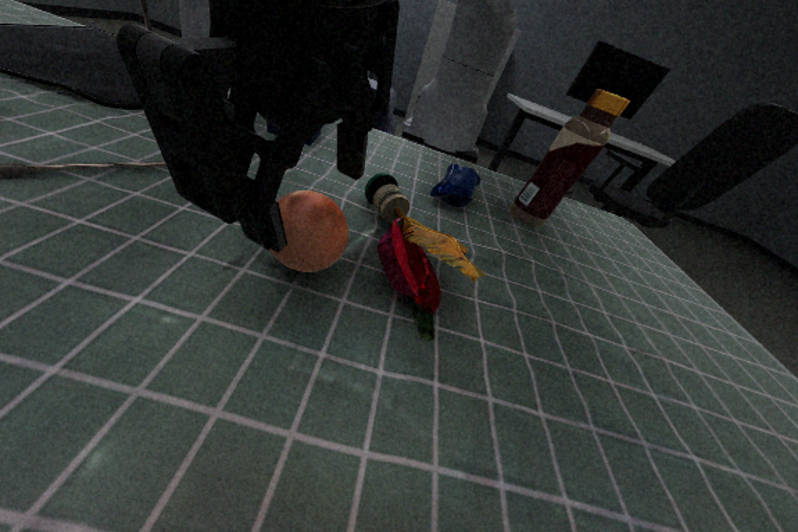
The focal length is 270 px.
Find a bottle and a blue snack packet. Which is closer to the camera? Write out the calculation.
Bottle: pixel (587, 125), depth ≈ 32.3 cm
Blue snack packet: pixel (458, 186), depth ≈ 36.4 cm
Compare the depths: 32.3 < 36.4
Closer: bottle
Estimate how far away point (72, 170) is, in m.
0.223
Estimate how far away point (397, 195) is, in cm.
28.1
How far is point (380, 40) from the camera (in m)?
0.151
